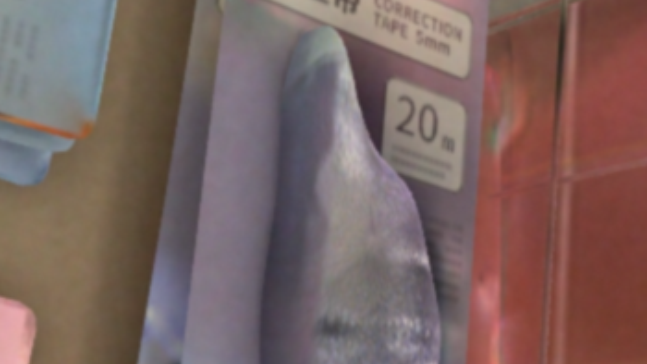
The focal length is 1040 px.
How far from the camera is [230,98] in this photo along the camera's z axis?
0.24 meters

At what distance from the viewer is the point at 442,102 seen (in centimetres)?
28.7

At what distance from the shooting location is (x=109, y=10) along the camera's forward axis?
0.23m

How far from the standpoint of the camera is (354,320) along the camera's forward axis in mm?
235

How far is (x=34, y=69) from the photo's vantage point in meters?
0.21

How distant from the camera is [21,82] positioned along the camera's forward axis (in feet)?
0.70

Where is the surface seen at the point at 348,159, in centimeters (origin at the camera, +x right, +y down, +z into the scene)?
(0.6, -0.5, 24.3)

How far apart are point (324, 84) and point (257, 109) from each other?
0.67 inches

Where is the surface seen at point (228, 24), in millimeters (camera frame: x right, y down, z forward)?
(-23, -37, 246)

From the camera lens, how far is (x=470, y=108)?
0.961 feet

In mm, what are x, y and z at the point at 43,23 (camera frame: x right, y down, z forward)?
(-60, -34, 217)

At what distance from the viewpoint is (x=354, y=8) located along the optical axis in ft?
0.90

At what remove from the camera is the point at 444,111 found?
0.29 metres

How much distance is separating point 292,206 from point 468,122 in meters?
0.07
